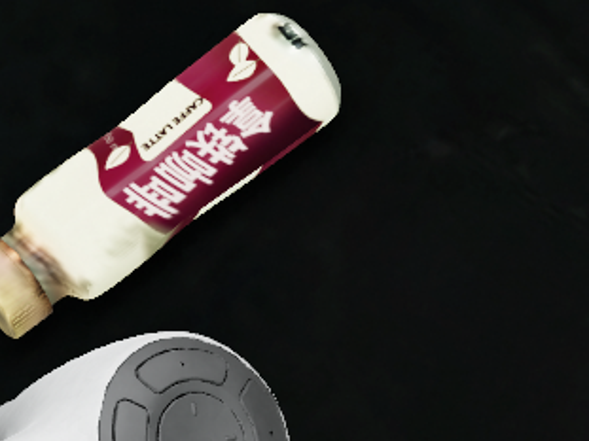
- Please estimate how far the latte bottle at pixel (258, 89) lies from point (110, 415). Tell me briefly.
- distance from the latte bottle at pixel (258, 89) to point (110, 415) is roughly 0.45 metres
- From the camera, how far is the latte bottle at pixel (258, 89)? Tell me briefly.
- From the lens, the latte bottle at pixel (258, 89) is about 1.55 metres away.
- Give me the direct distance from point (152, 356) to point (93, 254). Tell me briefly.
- A straight line from point (152, 356) to point (93, 254) would be 0.39 metres long.
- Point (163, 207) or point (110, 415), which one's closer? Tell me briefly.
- The nearer to the camera, of point (110, 415) and point (163, 207), is point (110, 415).
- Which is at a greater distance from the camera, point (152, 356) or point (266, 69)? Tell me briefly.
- Of point (152, 356) and point (266, 69), the camera is farther from point (266, 69).
